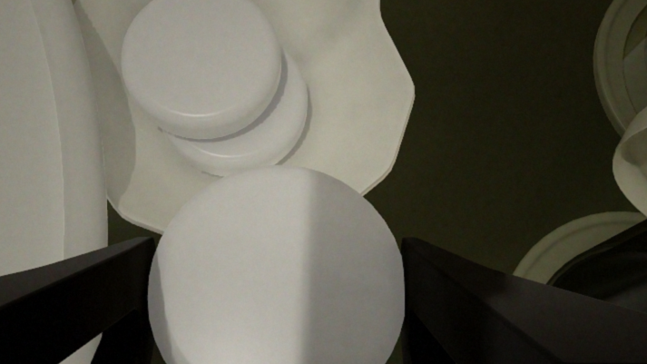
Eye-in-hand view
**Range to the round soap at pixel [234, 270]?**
12 centimeters.

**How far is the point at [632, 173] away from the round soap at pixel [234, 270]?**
15 centimeters.

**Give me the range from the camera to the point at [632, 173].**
22 centimeters.

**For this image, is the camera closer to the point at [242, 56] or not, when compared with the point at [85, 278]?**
No.

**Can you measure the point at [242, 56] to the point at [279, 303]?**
10 centimeters.

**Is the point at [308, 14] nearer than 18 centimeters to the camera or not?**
No.

